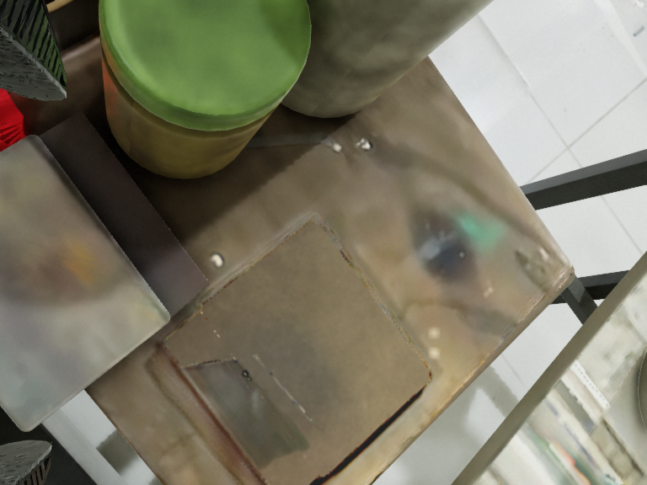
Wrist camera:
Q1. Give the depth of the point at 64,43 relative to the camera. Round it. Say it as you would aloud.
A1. Thirty-five centimetres.

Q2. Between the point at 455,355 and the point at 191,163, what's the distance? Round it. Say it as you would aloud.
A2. Twenty centimetres.

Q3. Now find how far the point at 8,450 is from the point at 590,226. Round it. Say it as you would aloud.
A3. One hundred thirty-seven centimetres.

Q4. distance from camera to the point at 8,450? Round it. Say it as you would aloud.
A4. Seventeen centimetres.

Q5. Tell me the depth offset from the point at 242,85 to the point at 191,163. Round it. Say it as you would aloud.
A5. Seven centimetres.

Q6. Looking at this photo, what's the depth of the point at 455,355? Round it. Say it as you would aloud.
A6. Forty centimetres.

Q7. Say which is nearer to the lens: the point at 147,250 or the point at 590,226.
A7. The point at 147,250.

